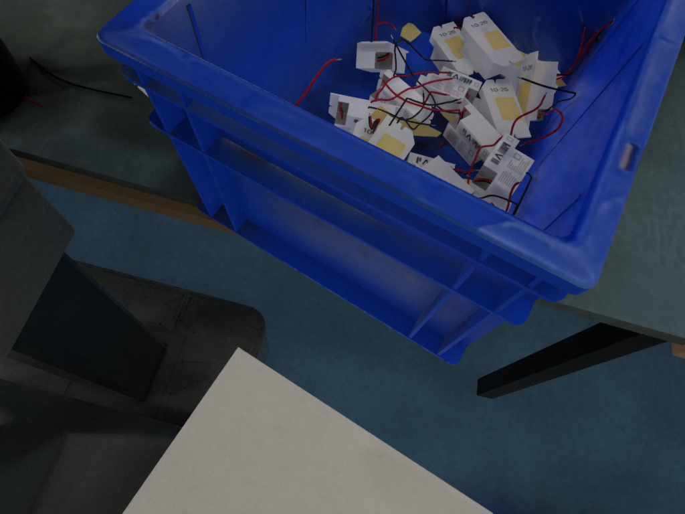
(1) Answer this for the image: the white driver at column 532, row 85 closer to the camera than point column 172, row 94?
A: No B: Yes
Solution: A
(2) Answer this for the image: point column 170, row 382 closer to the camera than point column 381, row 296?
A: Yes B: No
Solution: B
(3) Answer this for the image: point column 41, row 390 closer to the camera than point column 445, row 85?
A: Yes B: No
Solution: B
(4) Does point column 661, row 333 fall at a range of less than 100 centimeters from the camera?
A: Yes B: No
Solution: A
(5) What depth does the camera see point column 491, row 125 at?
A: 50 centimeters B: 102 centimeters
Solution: A
